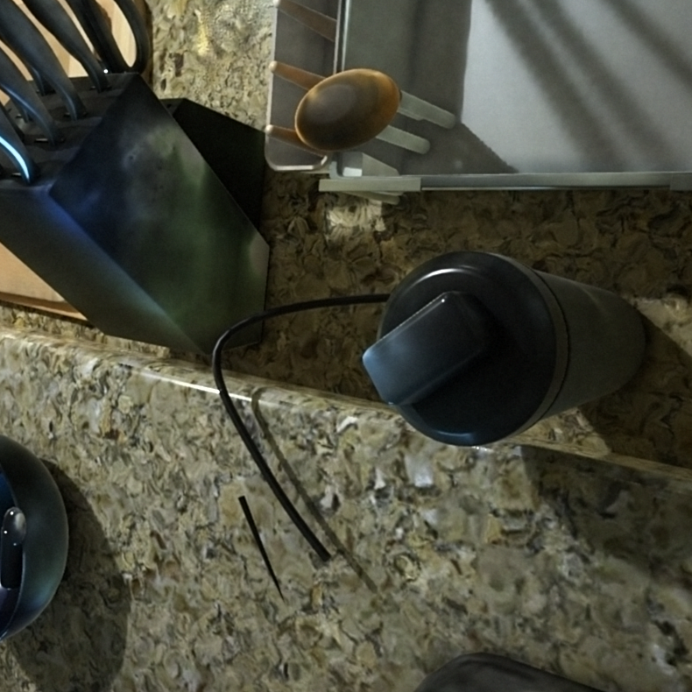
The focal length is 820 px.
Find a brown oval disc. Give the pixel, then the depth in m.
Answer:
[339, 123], 0.516 m

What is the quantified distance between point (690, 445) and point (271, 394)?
0.269 metres

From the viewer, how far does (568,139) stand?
1.756ft

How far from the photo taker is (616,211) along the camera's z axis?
53.8 cm

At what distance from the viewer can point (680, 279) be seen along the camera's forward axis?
517mm

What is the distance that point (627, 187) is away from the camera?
1.472 feet

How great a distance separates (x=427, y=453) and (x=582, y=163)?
0.210 metres

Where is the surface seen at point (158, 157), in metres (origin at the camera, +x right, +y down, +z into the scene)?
(-0.132, -0.133, 0.580)

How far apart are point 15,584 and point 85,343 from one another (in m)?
0.264

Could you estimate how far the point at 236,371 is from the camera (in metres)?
0.722

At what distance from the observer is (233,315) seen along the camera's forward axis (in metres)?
0.669

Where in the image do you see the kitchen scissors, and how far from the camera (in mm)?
[86,1], 557 mm

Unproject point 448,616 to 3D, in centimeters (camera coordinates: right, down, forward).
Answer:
(6.0, 15.8, 47.8)

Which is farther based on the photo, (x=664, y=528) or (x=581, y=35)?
(x=581, y=35)

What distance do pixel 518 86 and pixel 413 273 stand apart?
22.4 centimetres

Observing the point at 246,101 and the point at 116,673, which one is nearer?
the point at 116,673

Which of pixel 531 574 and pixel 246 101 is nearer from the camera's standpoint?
pixel 531 574

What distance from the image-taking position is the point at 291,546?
21.34 inches

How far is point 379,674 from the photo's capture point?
50.6 centimetres
